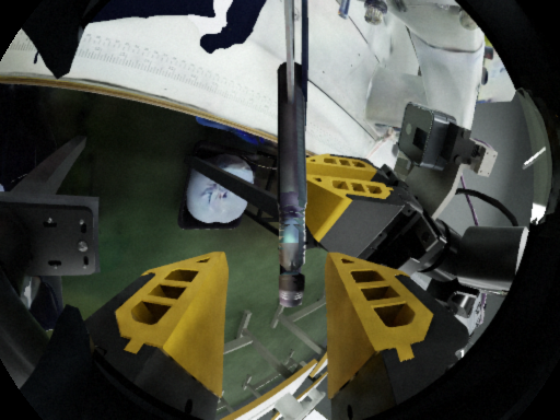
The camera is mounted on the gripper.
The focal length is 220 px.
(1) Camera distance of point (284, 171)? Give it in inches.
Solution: Around 3.5in
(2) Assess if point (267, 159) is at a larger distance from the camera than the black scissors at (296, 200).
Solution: Yep
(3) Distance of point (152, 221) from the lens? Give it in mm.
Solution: Around 955mm
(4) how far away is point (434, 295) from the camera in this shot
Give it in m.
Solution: Around 0.187m
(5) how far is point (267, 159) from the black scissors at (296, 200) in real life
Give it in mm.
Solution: Around 1287mm
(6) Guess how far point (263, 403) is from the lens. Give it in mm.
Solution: Around 953mm
